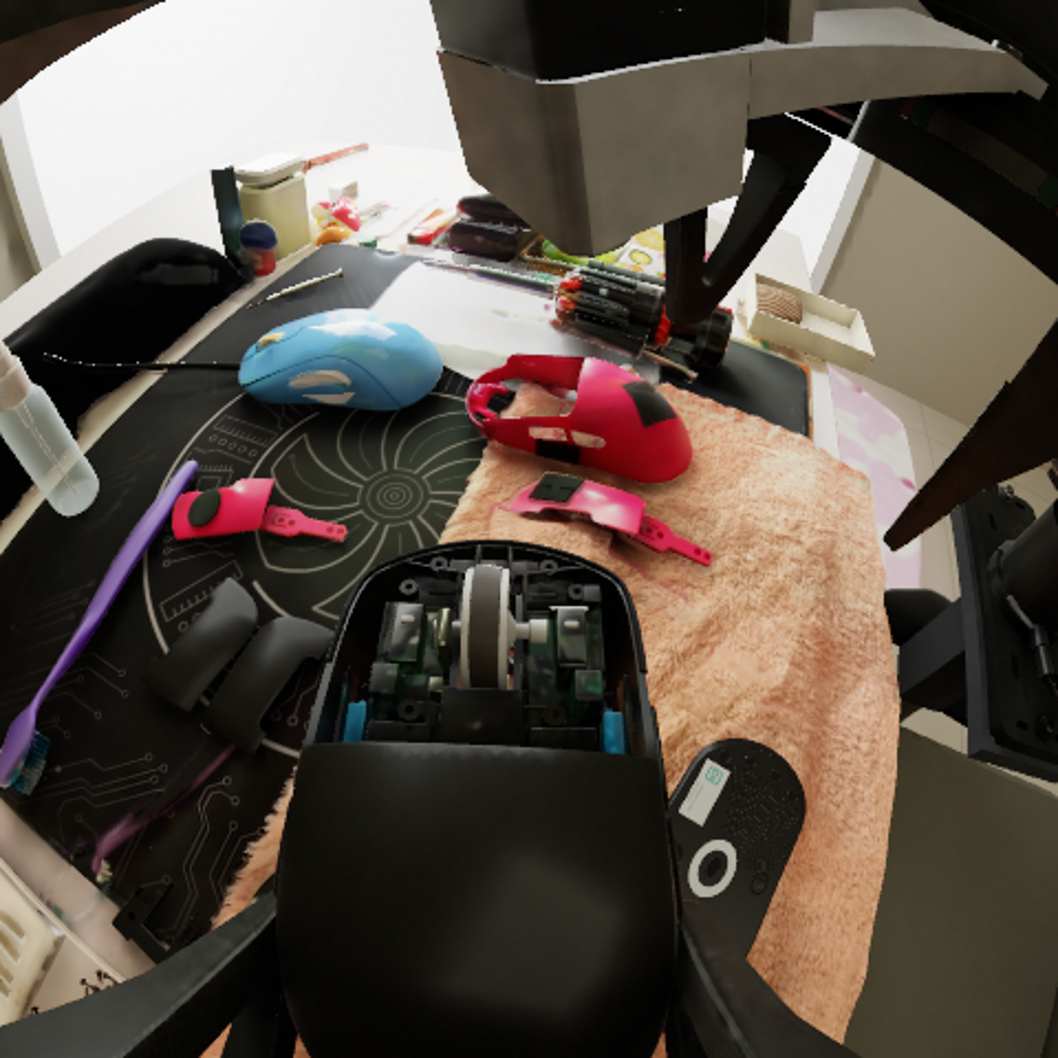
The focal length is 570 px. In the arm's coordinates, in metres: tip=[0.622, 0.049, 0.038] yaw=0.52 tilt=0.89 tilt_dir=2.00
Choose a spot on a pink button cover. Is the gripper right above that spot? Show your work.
Pink button cover: pixel (206, 508)
Where the gripper would land: (477, 914)
Offset right in the image: about -0.133 m
Offset up in the image: about 0.151 m
Image right, in the arm's axes = (cos(yaw), sin(yaw)) = (cos(0.52), sin(0.52)) = (0.868, 0.497)
Image up, in the arm's axes = (-sin(yaw), cos(yaw)) = (-0.497, 0.868)
Move = offset right * image right + offset up * image up = -0.133 * (0.868, 0.497) + 0.151 * (-0.497, 0.868) = (-0.190, 0.065) m
Target = tip + move = (0.622, 0.049) + (-0.190, 0.065) = (0.432, 0.114) m
Length of the move = sqrt((-0.190)^2 + 0.065^2) = 0.201 m
Lined up (within 0.02 m)? 0.201 >= 0.02, so no
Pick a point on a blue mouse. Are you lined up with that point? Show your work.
Blue mouse: pixel (413, 364)
Where the gripper would land: (477, 914)
Offset right in the image: about -0.048 m
Offset up in the image: about 0.246 m
Image right, in the arm's axes = (cos(yaw), sin(yaw)) = (cos(0.52), sin(0.52)) = (0.868, 0.497)
Image up, in the arm's axes = (-sin(yaw), cos(yaw)) = (-0.497, 0.868)
Move = offset right * image right + offset up * image up = -0.048 * (0.868, 0.497) + 0.246 * (-0.497, 0.868) = (-0.164, 0.190) m
Target = tip + move = (0.622, 0.049) + (-0.164, 0.190) = (0.458, 0.239) m
Length of the move = sqrt((-0.164)^2 + 0.190^2) = 0.251 m
Lined up (within 0.02 m)? 0.251 >= 0.02, so no
